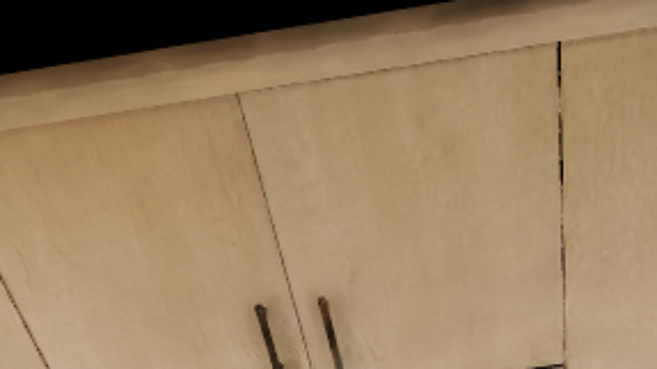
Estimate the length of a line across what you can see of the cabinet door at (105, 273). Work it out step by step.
Real size ≈ 38.4 cm
Edge pixels: (13, 298), (274, 228)
Size in pixels = √((274 − 13)² + (298 − 228)²) = 270 px
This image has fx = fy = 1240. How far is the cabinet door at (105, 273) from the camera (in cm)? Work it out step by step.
Distance = focal length × real size / size in pixels = 1240 × 38.4 / 270 = 176.4 cm
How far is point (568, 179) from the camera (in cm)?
161.4
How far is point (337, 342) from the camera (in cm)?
184.0
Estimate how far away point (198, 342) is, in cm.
182.6
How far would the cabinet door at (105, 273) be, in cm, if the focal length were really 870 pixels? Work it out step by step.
Distance = focal length × real size / size in pixels = 870 × 38.4 / 270 = 123.7 cm
